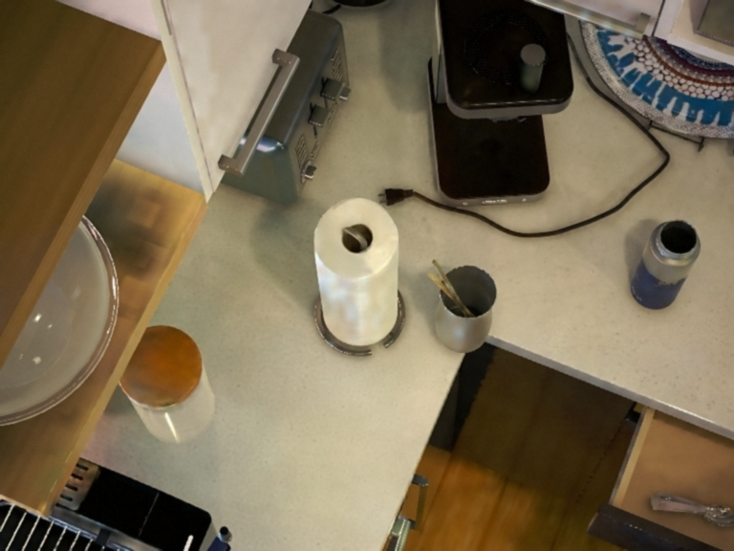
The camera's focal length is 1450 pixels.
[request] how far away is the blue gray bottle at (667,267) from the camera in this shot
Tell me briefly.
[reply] 2.07 m or so.
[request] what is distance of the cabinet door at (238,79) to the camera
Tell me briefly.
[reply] 1.68 m.
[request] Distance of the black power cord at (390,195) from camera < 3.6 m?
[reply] yes
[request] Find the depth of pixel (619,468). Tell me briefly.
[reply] Close to 2.60 m.
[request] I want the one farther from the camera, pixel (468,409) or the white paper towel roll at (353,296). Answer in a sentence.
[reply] Pixel (468,409) is deeper.
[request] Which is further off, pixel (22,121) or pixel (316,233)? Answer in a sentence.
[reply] Pixel (316,233) sits farther back.
